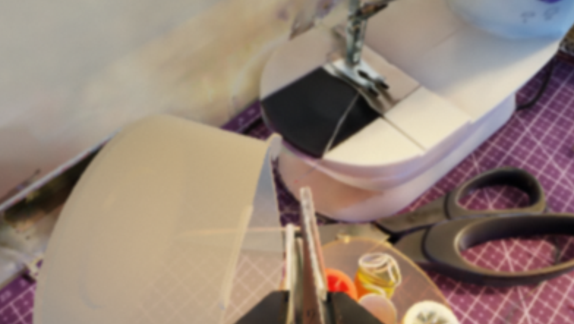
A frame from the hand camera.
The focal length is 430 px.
measured depth of the black handled scissors @ (428, 233) (cm) = 20.3
estimated depth of point (356, 197) (cm) = 21.6
point (278, 100) z distance from camera (cm) = 18.9
point (476, 299) camera depth (cm) = 19.6
